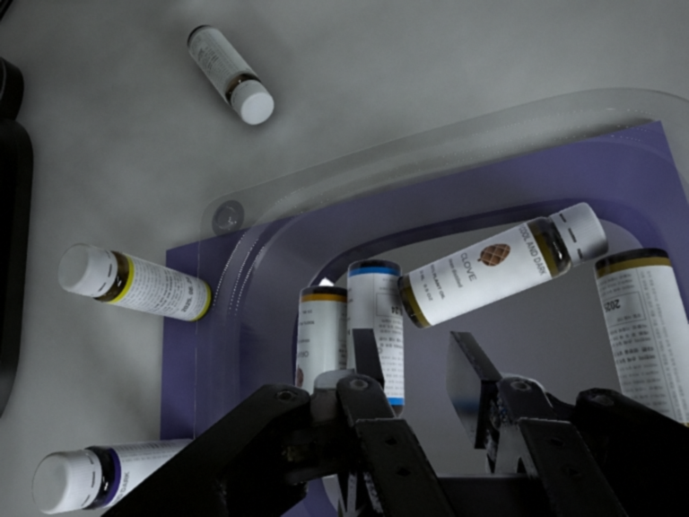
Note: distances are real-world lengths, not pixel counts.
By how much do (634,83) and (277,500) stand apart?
0.212 metres

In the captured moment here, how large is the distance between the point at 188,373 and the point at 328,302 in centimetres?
10.3

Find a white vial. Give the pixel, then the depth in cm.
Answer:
[206,41], 30.0 cm

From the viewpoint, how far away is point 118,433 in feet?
0.917

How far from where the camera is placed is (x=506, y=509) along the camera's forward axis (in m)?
0.090

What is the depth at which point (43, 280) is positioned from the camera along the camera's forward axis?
345mm

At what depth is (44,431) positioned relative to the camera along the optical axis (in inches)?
12.01

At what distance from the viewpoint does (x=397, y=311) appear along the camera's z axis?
0.206 m

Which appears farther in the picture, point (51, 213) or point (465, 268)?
point (51, 213)

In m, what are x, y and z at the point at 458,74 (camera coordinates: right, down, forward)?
(0.057, -0.091, 0.247)

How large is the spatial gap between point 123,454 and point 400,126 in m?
0.196

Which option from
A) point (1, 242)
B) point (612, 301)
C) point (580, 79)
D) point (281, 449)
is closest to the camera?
point (281, 449)

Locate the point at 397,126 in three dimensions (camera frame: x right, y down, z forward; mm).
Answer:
(27, -68, 255)

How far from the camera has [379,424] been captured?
10.2 centimetres

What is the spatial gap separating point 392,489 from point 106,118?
36.3 centimetres

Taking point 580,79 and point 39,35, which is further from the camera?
point 39,35

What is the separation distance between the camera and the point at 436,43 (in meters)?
0.258

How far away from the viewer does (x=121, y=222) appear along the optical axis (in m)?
0.326
